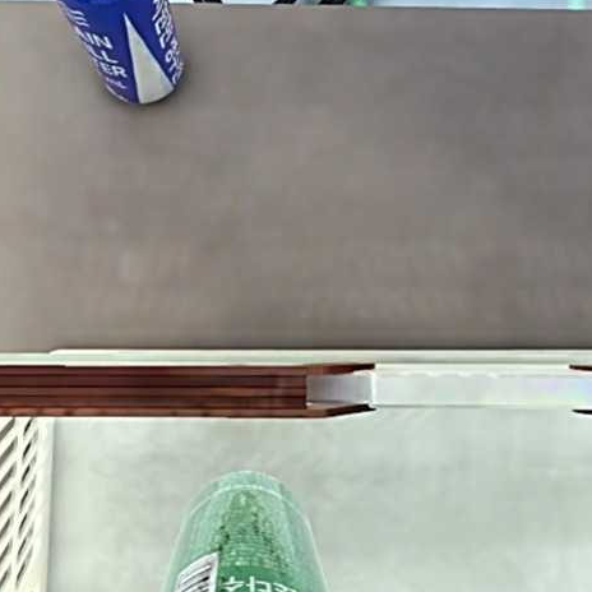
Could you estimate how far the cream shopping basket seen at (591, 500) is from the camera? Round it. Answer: 38 cm
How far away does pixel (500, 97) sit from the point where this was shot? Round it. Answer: 40 cm
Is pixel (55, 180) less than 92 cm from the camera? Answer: Yes
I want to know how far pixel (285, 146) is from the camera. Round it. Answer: 39 cm
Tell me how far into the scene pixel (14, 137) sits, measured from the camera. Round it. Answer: 38 cm
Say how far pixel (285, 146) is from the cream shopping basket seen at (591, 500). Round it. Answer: 27 cm
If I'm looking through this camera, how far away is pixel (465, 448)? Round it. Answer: 38 cm
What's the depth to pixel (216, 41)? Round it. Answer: 39 cm
